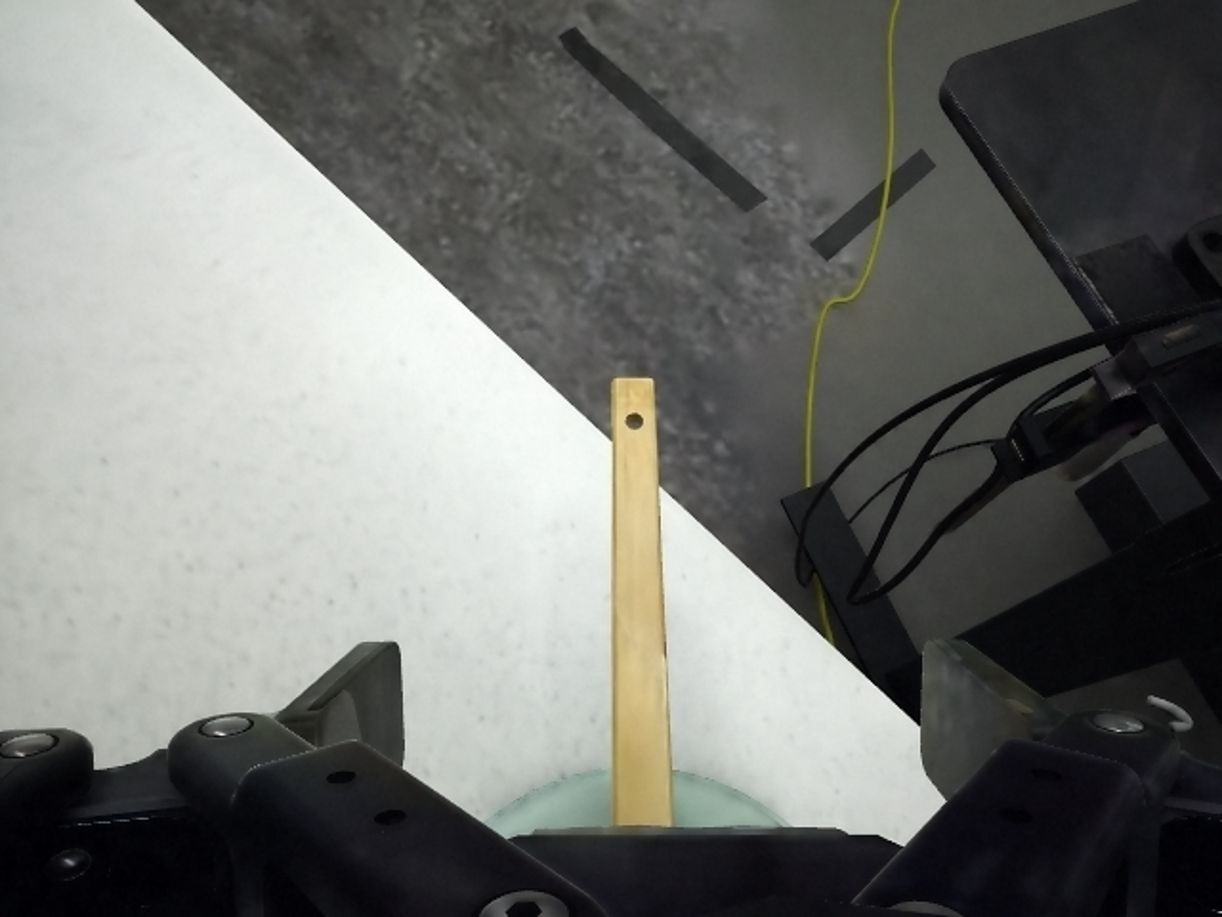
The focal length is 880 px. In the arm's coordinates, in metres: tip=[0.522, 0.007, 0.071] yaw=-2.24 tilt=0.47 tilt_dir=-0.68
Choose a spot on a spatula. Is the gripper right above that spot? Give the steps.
Spatula: pixel (629, 553)
Spot straight below the gripper: (637, 715)
Gap right in the picture ≈ -0.001 m
Gap up in the picture ≈ 0.044 m
Picture right, in the arm's axes = (cos(yaw), sin(yaw)) = (cos(-2.24), sin(-2.24)) = (-0.620, -0.784)
Picture up, in the arm's axes = (-sin(yaw), cos(yaw)) = (0.784, -0.620)
Move = gap right × picture right + gap up × picture up = -0.001 × (-0.620, -0.784) + 0.044 × (0.784, -0.620) = (0.035, -0.026) m
Target = tip + move = (0.522, 0.007) + (0.035, -0.026) = (0.557, -0.019) m
Distance to move = √(0.035² + (-0.026)²) = 0.044 m
Lined up (within 0.02 m)? 0.044 ≥ 0.02, so no
